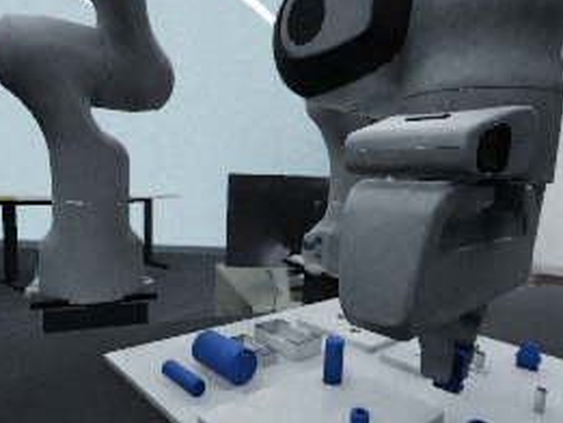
<question>Along the viewing direction, how far away is the large blue cylinder located at [221, 350] in cm? Reply in plain English.</question>
<answer>Roughly 37 cm from the viewpoint.</answer>
<question>How far back from the lens is point [389, 305] in cm? Reply in plain English.</question>
<answer>Point [389, 305] sits about 19 cm away.</answer>
<question>How far does the camera sit from point [216, 391] in cm? Reply in plain English.</question>
<answer>Its depth is about 35 cm.</answer>
